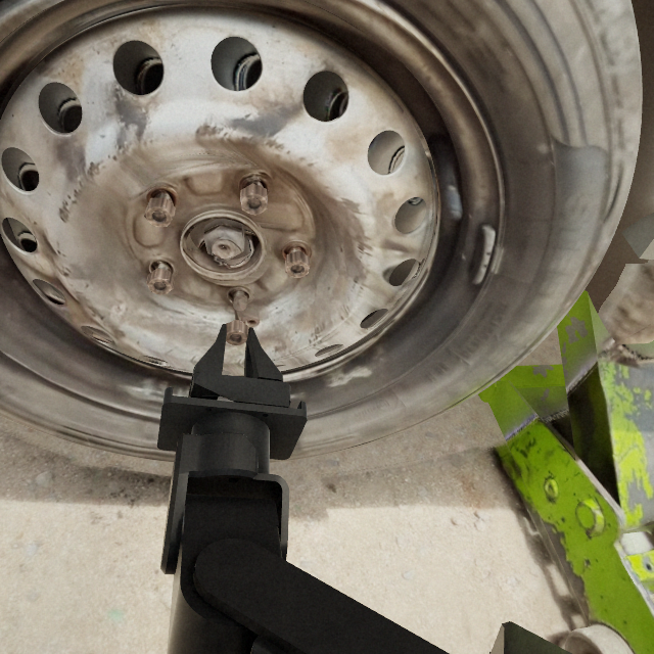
Find the distance between the spot at <492, 13> and the lug nut at <235, 337>. Answer in a sentence.
I get 0.302 meters.
The spot at <264, 99> is how far from the camera? Tell me briefly.
Estimated at 0.361 meters.
Tell me how far into the scene the lug nut at <235, 337> sits, measured from the camera. Tell me briefly.
Roughly 0.483 meters.
Taking the spot at <271, 147> as the closer one, how much farther is the spot at <512, 295>? Tell me briefly.
Something like 0.110 meters.
